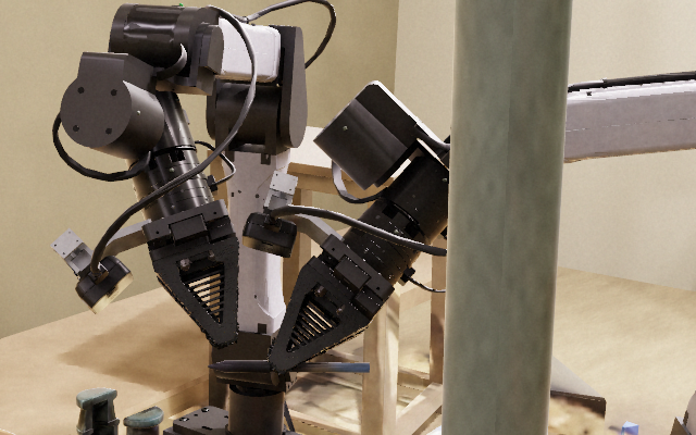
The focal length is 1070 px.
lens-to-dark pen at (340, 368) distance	83.6 centimeters
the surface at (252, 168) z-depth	110.0 centimeters
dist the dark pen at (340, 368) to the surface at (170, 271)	15.2 centimeters
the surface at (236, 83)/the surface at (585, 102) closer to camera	the surface at (585, 102)
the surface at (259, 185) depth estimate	110.2 centimeters
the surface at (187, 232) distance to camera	80.2 centimeters
